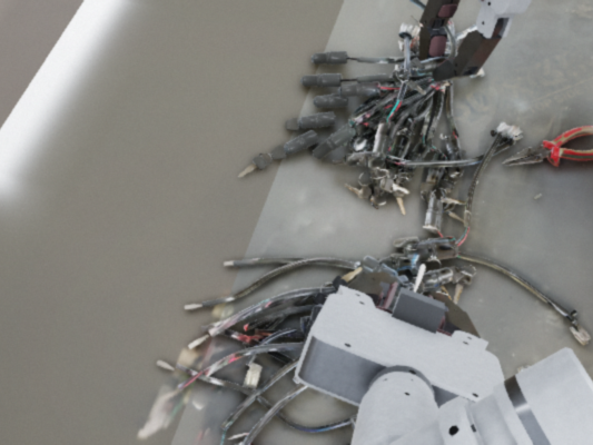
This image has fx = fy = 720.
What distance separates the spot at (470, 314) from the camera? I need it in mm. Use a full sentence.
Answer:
From the viewpoint of this photo, the spot at (470, 314) is 1003 mm away.
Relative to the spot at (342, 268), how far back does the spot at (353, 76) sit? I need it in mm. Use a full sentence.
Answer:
How much farther the spot at (353, 76) is than the spot at (342, 268) from the camera: 190 mm.
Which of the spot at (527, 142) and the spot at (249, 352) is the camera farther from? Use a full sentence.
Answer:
Looking at the spot at (527, 142) and the spot at (249, 352), the one further back is the spot at (527, 142).
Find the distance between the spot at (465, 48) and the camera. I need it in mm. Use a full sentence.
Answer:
Along the camera's viewing axis, the spot at (465, 48) is 1019 mm out.
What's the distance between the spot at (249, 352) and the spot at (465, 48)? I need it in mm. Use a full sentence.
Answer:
The distance from the spot at (249, 352) to the spot at (465, 48) is 524 mm.
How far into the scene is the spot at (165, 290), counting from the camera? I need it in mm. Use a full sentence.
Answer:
In camera coordinates, the spot at (165, 290) has a depth of 1037 mm.
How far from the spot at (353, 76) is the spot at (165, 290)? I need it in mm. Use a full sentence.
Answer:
The spot at (165, 290) and the spot at (353, 76) are 496 mm apart.
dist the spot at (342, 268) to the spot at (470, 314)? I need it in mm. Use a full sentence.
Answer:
In the real scene, the spot at (342, 268) and the spot at (470, 314) are separated by 193 mm, point to point.
